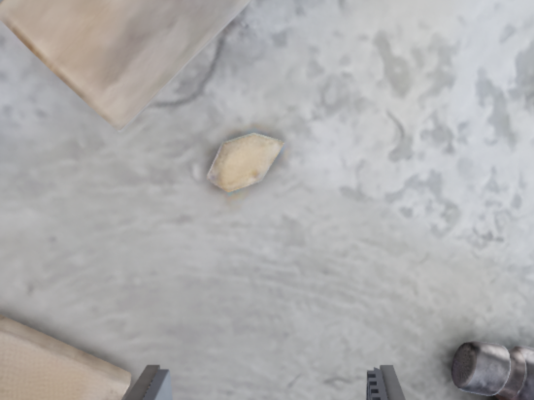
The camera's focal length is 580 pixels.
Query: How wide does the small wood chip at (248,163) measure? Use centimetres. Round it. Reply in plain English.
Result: The physical width of the small wood chip at (248,163) comes out to 2 cm.
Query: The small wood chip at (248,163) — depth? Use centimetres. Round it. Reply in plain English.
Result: From where the picture was taken, the small wood chip at (248,163) is about 25 cm away.
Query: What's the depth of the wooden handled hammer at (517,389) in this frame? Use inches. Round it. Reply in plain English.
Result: In this image, the depth of the wooden handled hammer at (517,389) is roughly 11 in.
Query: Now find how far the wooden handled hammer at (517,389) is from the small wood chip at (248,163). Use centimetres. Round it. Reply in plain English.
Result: Between the small wood chip at (248,163) and the wooden handled hammer at (517,389), the distance is 17 cm.
